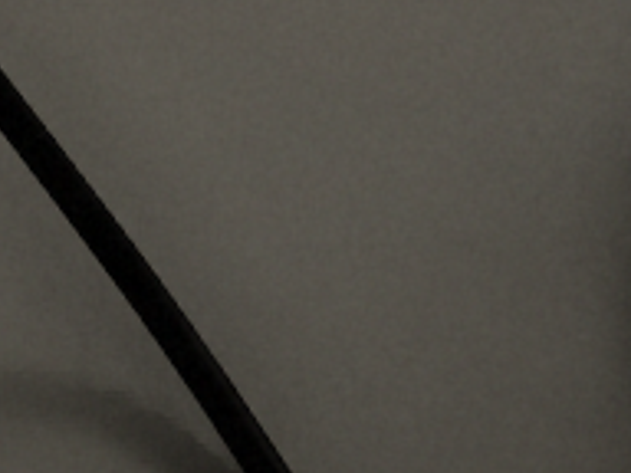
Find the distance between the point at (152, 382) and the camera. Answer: I'd say 269 millimeters.
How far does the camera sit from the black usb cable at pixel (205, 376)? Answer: I'd say 262 millimeters.
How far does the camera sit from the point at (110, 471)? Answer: Roughly 262 millimeters from the viewpoint.
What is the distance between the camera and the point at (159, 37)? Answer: About 297 millimeters.
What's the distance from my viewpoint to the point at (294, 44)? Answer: It's roughly 298 millimeters from the lens.
